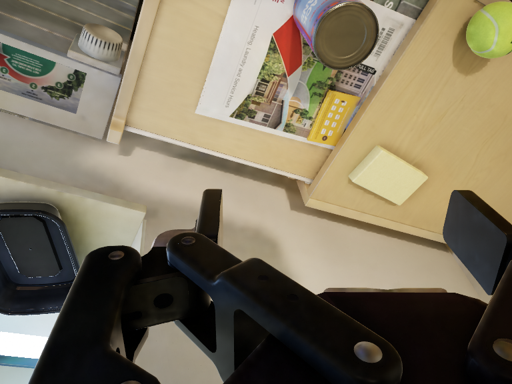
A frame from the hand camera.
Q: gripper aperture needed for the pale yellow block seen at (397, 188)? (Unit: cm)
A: 7.2 cm
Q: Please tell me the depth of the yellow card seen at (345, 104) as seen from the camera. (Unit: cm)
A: 62.7 cm
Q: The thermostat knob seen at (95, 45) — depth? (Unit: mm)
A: 625 mm
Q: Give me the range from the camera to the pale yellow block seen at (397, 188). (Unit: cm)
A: 68.5 cm
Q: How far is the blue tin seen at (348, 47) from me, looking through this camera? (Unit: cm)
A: 46.0 cm
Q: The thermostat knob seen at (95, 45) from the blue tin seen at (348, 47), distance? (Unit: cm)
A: 39.0 cm
